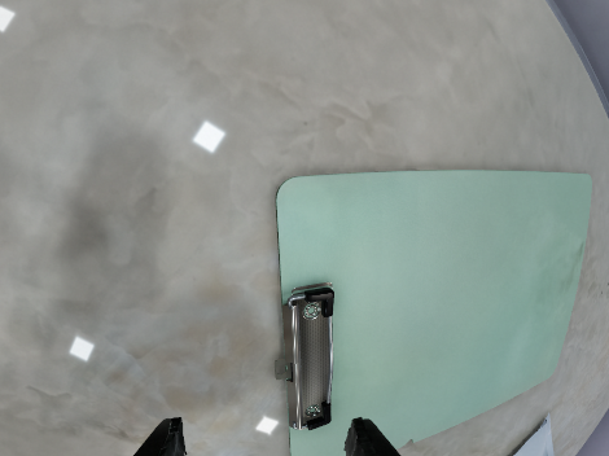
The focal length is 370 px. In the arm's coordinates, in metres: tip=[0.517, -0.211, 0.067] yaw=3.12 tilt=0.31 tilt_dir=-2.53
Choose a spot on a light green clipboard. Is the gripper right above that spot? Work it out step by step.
Light green clipboard: at (364, 299)
Going straight down, the gripper lands at: (215, 298)
Offset right in the picture: about 0.086 m
Offset up in the picture: about -0.009 m
Picture right, in the arm's axes = (cos(yaw), sin(yaw)) = (cos(3.12), sin(3.12)) = (-1.000, 0.022)
Picture up, in the arm's axes = (-sin(yaw), cos(yaw)) = (-0.022, -1.000)
Move = offset right * picture right + offset up * picture up = 0.086 * (-1.000, 0.022) + (-0.009) * (-0.022, -1.000) = (-0.086, 0.011) m
Target = tip + move = (0.517, -0.211) + (-0.086, 0.011) = (0.431, -0.200) m
Distance to move = sqrt((-0.086)^2 + 0.011^2) = 0.087 m
Lined up (within 0.02 m)? 0.087 >= 0.02, so no
